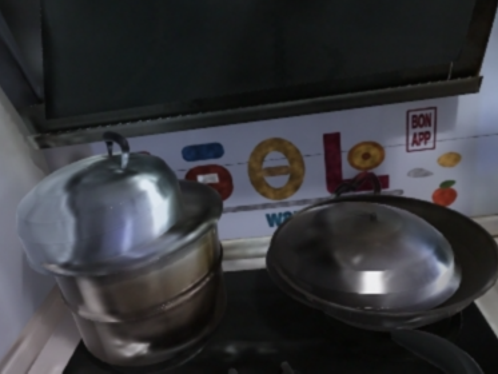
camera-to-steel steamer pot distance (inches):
25.9
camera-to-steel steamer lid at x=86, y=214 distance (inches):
23.9
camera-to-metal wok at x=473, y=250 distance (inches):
27.5
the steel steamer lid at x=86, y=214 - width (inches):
10.4
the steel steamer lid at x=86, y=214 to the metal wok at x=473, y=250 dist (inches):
24.3
